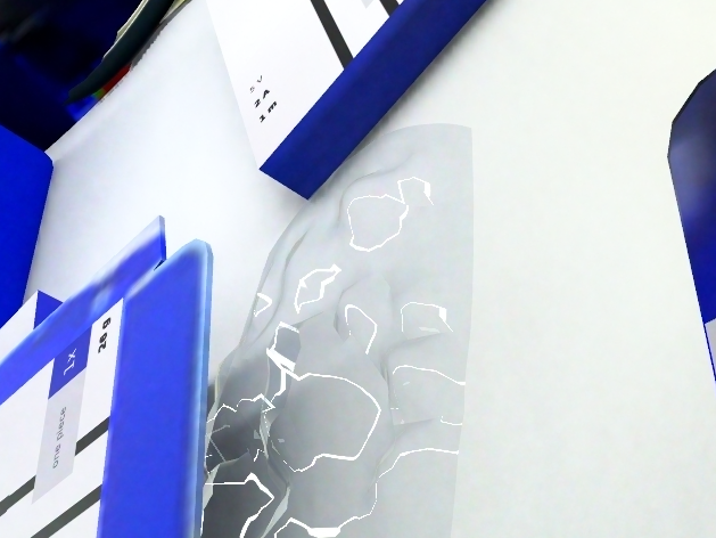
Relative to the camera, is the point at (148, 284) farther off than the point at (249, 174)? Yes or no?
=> No.
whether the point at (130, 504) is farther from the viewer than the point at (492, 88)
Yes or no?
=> No.
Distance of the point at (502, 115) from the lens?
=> 30.3 cm.
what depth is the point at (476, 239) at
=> 28.8 cm.
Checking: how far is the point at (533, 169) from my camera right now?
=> 28.4 cm.
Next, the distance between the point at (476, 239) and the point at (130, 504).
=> 10.2 cm.
